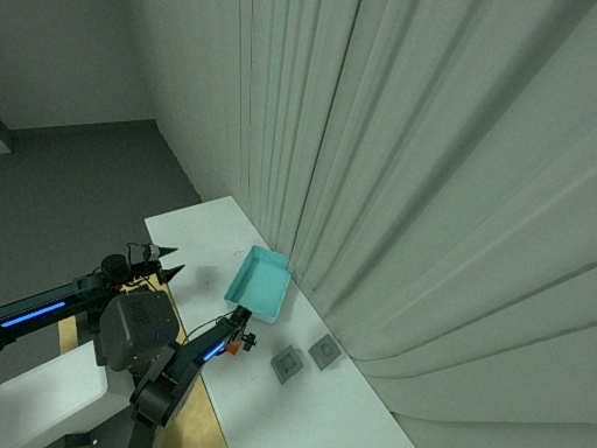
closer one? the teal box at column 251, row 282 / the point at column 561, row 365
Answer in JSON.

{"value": "point at column 561, row 365"}

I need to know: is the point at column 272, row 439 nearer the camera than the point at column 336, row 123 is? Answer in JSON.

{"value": false}

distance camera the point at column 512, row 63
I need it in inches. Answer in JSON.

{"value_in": 11.9}

